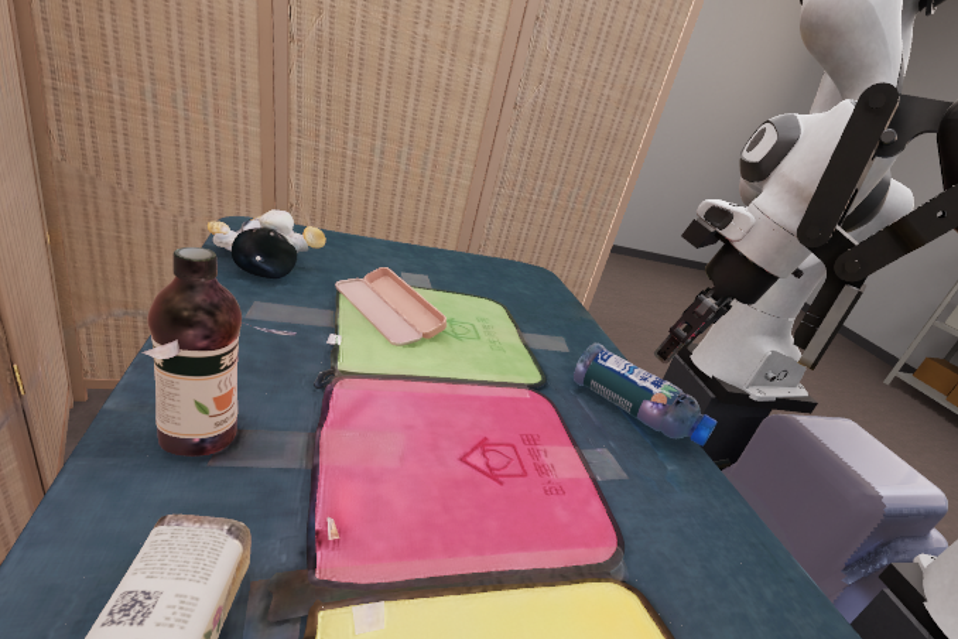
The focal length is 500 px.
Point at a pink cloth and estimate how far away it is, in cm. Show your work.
Pixel: (387, 460)
Opposite edges: (310, 479), (606, 479)
Apparent size = 606 − 310 = 296 px
True size ≈ 32.0 cm
Distance from the camera = focal length × true size / apparent size = 500 × 32.0 / 296 = 54.1 cm
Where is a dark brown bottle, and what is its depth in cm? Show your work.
Pixel: (207, 351)
Opposite edges: (154, 298), (253, 467)
Apparent size = √((253 − 154)² + (467 − 298)²) = 196 px
True size ≈ 17.5 cm
Distance from the camera = focal length × true size / apparent size = 500 × 17.5 / 196 = 44.6 cm
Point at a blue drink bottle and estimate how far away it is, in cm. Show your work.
Pixel: (671, 419)
Opposite edges: (580, 357), (696, 426)
Apparent size = √((696 − 580)² + (426 − 357)²) = 135 px
True size ≈ 18.4 cm
Distance from the camera = focal length × true size / apparent size = 500 × 18.4 / 135 = 68.1 cm
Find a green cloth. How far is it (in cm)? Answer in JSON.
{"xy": [486, 325], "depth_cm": 84.9}
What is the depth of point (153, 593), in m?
0.29
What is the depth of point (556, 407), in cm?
68.4
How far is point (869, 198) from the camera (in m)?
0.59
